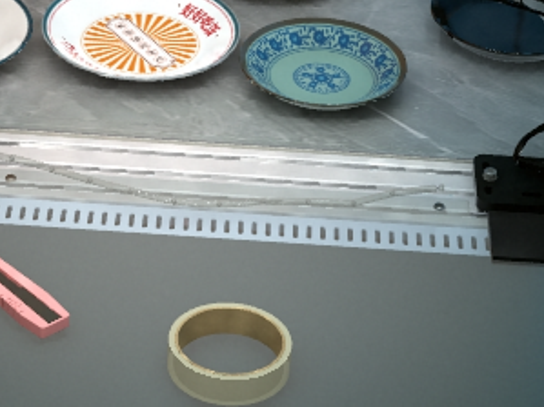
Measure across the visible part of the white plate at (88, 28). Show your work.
True size ≈ 17.7 cm
Edges: (41, 29), (240, 29)
Apparent size = 240 - 41 = 199 px
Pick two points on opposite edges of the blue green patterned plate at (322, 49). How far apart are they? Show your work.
True size ≈ 14.7 cm
Edges: (240, 63), (407, 63)
Apparent size = 407 - 240 = 167 px
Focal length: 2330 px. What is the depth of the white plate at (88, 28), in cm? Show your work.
Distance = focal length * true size / apparent size = 2330 * 17.7 / 199 = 207.2 cm
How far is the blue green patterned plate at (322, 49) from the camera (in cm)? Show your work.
Distance = focal length * true size / apparent size = 2330 * 14.7 / 167 = 205.1 cm
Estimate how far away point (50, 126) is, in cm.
197.8
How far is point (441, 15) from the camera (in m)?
2.129
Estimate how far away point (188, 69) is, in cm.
204.2
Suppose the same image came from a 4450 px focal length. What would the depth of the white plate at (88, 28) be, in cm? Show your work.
Distance = focal length * true size / apparent size = 4450 * 17.7 / 199 = 395.8 cm
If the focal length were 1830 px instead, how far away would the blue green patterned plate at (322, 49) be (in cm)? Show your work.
Distance = focal length * true size / apparent size = 1830 * 14.7 / 167 = 161.1 cm
